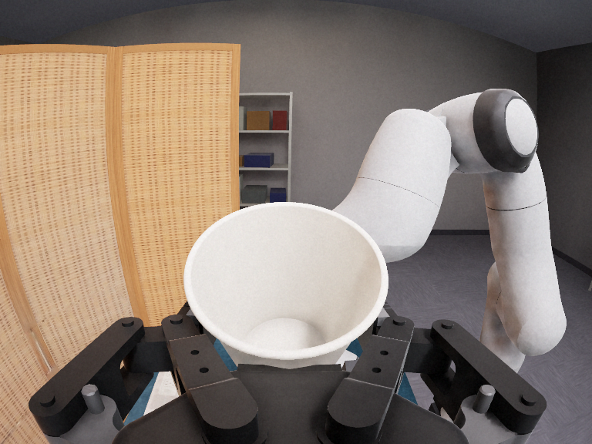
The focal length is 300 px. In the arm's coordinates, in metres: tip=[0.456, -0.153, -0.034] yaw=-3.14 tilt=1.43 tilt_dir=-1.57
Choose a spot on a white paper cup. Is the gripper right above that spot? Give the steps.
White paper cup: pixel (293, 297)
Spot straight below the gripper: (286, 351)
Error right in the picture: about 0.003 m
Error up in the picture: about 0.015 m
Picture right, in the arm's axes = (cos(yaw), sin(yaw)) = (cos(-3.14), sin(-3.14)) = (-1.000, -0.002)
Picture up, in the arm's axes = (-sin(yaw), cos(yaw)) = (0.002, -1.000)
Move = error right * picture right + error up * picture up = 0.003 * (-1.000, -0.002) + 0.015 * (0.002, -1.000) = (-0.003, -0.015) m
Goal = tip + move = (0.456, -0.153) + (-0.003, -0.015) = (0.453, -0.168) m
Distance to move = sqrt((-0.003)^2 + (-0.015)^2) = 0.015 m
Lined up (within 0.02 m)? 0.015 < 0.02, so yes
